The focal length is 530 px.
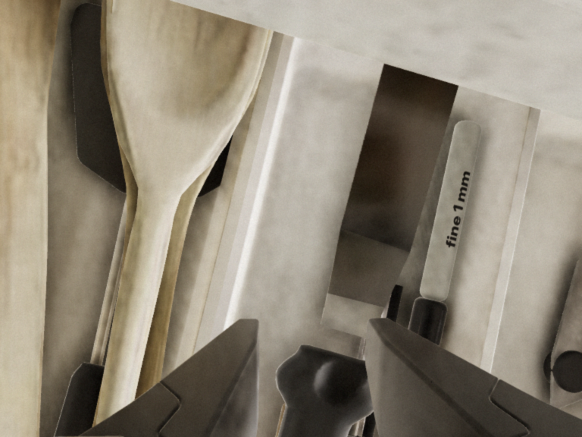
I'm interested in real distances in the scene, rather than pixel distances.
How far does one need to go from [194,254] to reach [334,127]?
8.1 cm

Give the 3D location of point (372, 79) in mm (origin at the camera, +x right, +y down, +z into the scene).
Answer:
(34, -58, 224)

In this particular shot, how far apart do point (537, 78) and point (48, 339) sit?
0.19m

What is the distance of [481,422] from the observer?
0.06m

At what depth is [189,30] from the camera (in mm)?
165

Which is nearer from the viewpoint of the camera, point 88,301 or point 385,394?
point 385,394

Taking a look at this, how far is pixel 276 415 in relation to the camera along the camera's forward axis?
0.22 metres

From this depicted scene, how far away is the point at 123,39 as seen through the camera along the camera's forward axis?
0.16 metres

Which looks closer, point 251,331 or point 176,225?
point 251,331

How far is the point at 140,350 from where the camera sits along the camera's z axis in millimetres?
172

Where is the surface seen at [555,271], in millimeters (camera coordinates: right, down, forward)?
(121, 24, 243)

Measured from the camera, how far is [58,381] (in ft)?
0.68

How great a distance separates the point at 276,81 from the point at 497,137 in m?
0.09

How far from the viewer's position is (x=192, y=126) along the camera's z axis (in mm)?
165

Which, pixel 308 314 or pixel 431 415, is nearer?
pixel 431 415

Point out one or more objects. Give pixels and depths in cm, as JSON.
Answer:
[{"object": "pale wooden spoon", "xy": [155, 99], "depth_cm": 16.4}]

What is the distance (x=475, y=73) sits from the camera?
4.19 inches

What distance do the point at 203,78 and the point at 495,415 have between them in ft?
0.43
